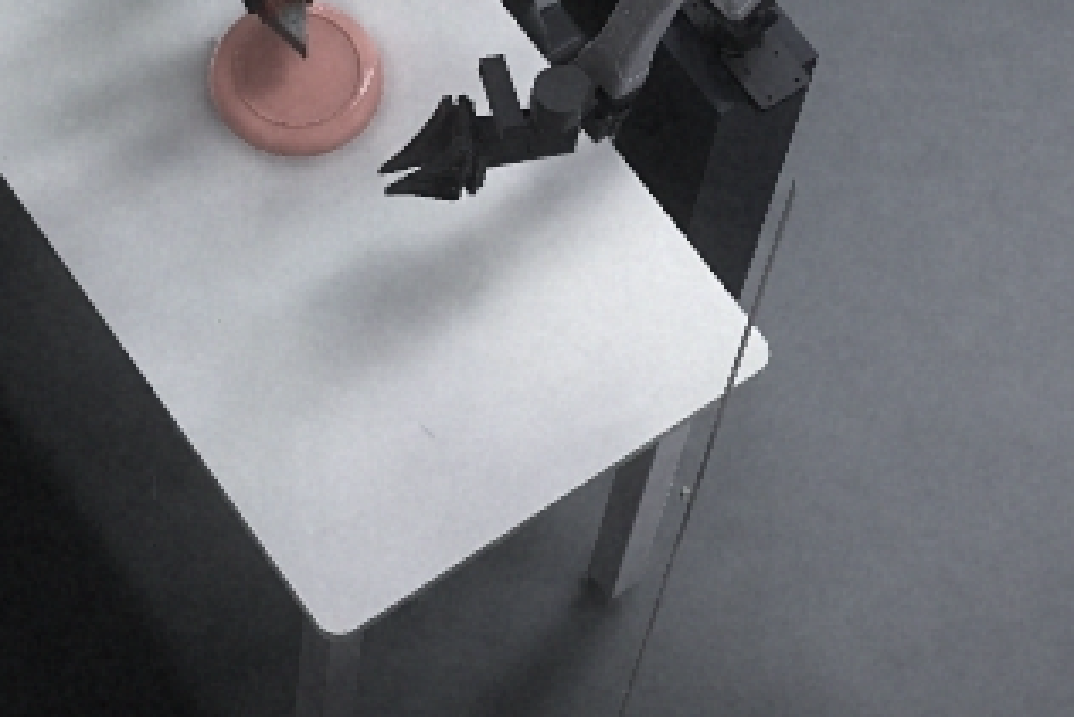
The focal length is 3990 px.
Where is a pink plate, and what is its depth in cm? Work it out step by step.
Position in the image: (287, 93)
Edges: (214, 98), (383, 64)
Span in the image = sqrt((383 - 214)^2 + (98 - 64)^2) = 172 px
Physical span: about 19.6 cm
Depth = focal length * physical span / span in the image = 3990 * 19.6 / 172 = 454.7 cm
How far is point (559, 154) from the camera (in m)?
4.292
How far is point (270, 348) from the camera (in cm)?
438.5
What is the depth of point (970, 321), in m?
5.224
